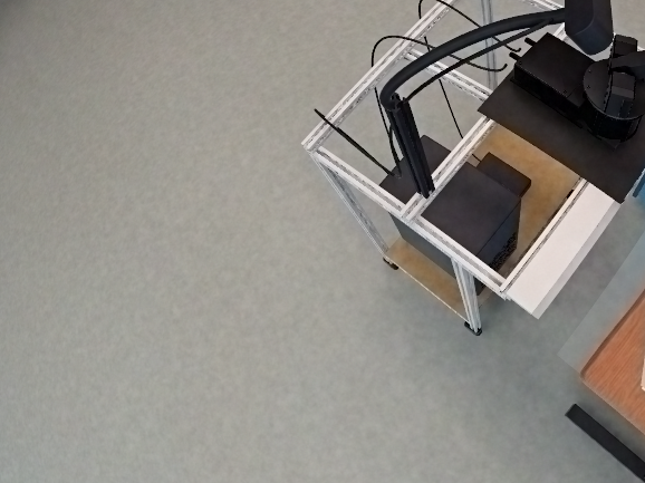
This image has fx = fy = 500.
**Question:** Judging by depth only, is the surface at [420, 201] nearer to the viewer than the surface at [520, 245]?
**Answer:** yes

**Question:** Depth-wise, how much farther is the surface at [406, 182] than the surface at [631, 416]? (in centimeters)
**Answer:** 48.1 cm

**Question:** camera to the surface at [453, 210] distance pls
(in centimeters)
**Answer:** 93.4 cm

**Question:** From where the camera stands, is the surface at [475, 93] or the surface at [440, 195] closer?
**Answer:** the surface at [475, 93]

